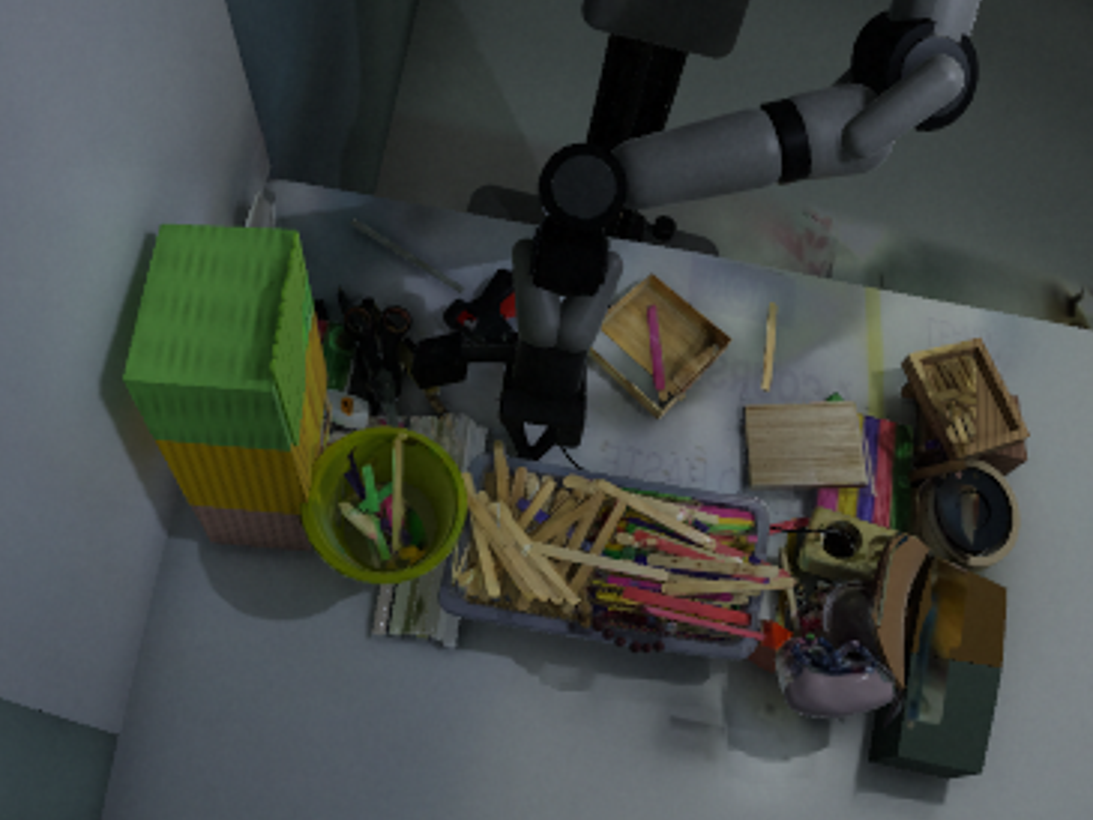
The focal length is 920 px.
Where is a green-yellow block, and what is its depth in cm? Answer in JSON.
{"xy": [193, 342], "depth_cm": 59.1}
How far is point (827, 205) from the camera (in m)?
1.92
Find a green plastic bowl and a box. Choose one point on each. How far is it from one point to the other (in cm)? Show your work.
Green plastic bowl: at (447, 486), depth ≈ 72.0 cm
Box: at (941, 728), depth ≈ 62.3 cm
Difference in the image plane ≈ 46.1 cm
Depth difference = 72.0 - 62.3 = 9.7 cm
Straight-line distance = sqrt(difference in the image plane^2 + depth difference^2) = sqrt(46.1^2 + 9.7^2) = 47.1 cm
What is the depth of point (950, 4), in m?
0.58
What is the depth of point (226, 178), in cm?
83.0
